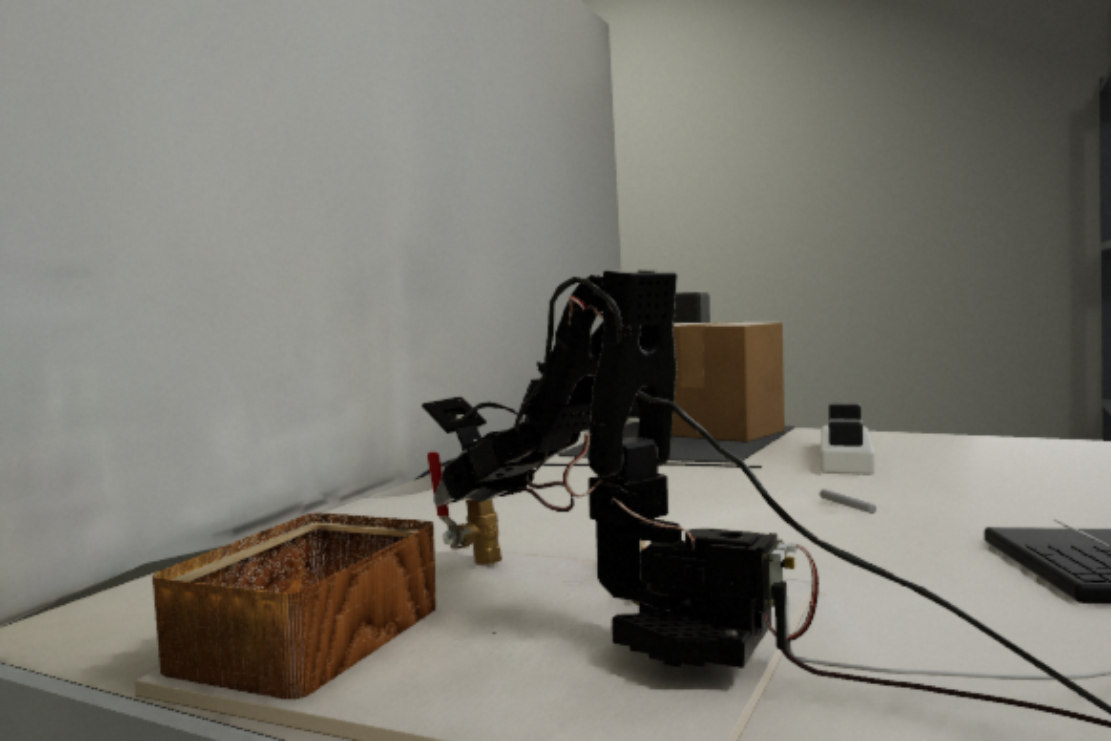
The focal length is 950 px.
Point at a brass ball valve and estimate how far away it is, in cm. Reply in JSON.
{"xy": [485, 514], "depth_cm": 88.5}
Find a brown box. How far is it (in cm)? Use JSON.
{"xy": [315, 610], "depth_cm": 61.1}
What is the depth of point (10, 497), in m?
0.805
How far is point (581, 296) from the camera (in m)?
0.670
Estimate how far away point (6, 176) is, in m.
0.815
